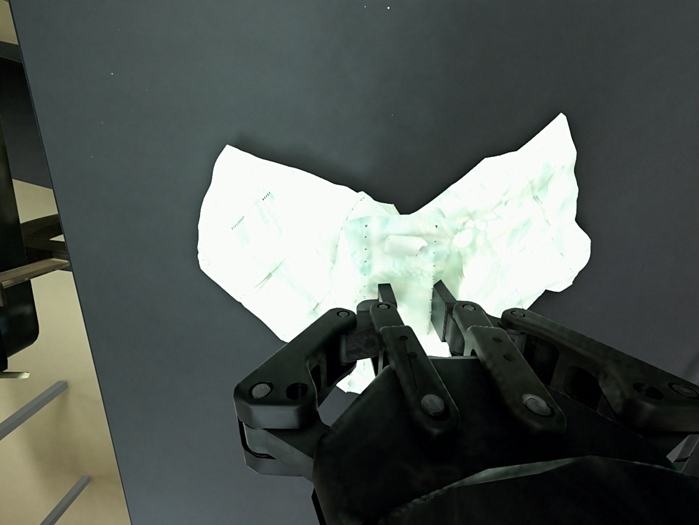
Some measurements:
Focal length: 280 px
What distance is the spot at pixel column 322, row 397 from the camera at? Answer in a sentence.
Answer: The estimated depth of the spot at pixel column 322, row 397 from the camera is 10.5 cm.
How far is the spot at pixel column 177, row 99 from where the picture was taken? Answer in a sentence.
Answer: The spot at pixel column 177, row 99 appears at a camera distance of 17.0 cm.
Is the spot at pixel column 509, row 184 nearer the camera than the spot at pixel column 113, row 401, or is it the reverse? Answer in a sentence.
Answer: Between the spot at pixel column 509, row 184 and the spot at pixel column 113, row 401, the one closer to the camera is the spot at pixel column 509, row 184.
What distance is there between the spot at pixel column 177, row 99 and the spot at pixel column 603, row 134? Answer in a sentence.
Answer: The Euclidean distance from the spot at pixel column 177, row 99 to the spot at pixel column 603, row 134 measures 26.9 cm.
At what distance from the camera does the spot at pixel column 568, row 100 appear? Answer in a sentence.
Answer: The range from the camera to the spot at pixel column 568, row 100 is 17.0 cm.
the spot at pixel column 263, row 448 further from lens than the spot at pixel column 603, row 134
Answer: no
